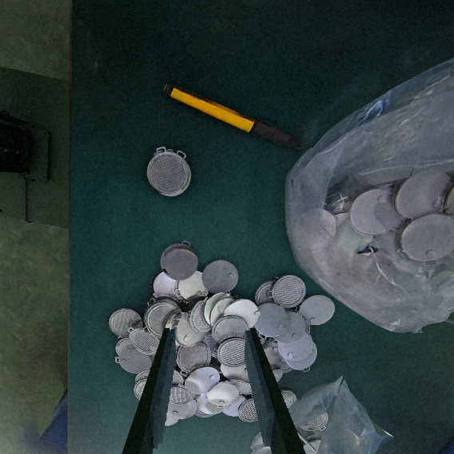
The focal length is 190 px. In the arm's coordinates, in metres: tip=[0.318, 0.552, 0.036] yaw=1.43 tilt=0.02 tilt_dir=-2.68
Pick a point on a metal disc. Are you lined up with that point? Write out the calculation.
Metal disc: at (234, 350)
Where the gripper would land: (208, 279)
Offset right in the image ≈ 0.030 m
Offset up in the image ≈ -0.079 m
Image right, in the arm's axes = (cos(yaw), sin(yaw)) = (cos(1.43), sin(1.43)) = (0.140, 0.990)
Image up, in the arm's axes = (-sin(yaw), cos(yaw)) = (-0.990, 0.140)
Move = offset right * image right + offset up * image up = 0.030 * (0.140, 0.990) + (-0.079) * (-0.990, 0.140) = (0.082, 0.019) m
Target = tip + move = (0.318, 0.552) + (0.082, 0.019) = (0.400, 0.571) m
Length of the move = sqrt(0.082^2 + 0.019^2) = 0.084 m
Lined up (within 0.02 m)? 0.084 >= 0.02, so no
